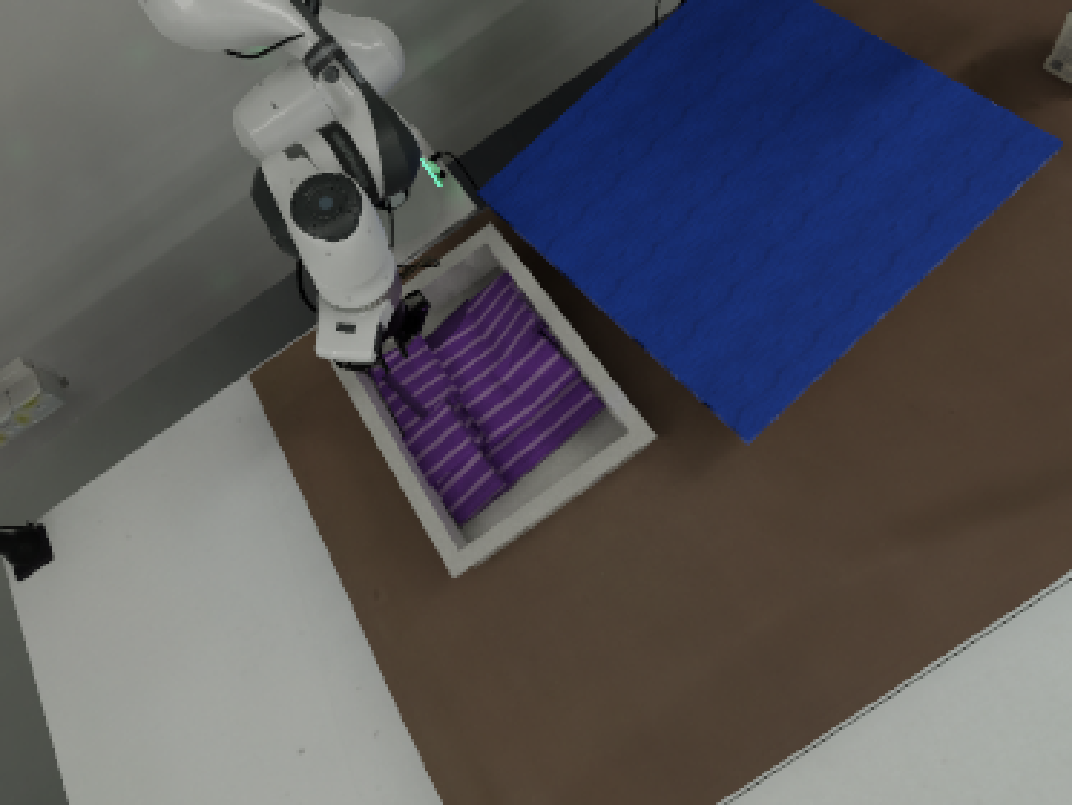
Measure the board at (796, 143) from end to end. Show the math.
Physical span: about 50.1 cm
Opposite edges: (612, 319), (897, 48)
Span in the image = sqrt((897 - 612)^2 + (319 - 48)^2) = 393 px
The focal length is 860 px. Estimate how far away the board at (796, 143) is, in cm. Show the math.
Distance = focal length * physical span / span in the image = 860 * 50.1 / 393 = 109.6 cm
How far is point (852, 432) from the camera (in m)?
1.02
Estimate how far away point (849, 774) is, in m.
0.89
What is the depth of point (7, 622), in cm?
213.6
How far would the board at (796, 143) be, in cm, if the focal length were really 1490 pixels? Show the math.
Distance = focal length * physical span / span in the image = 1490 * 50.1 / 393 = 189.9 cm
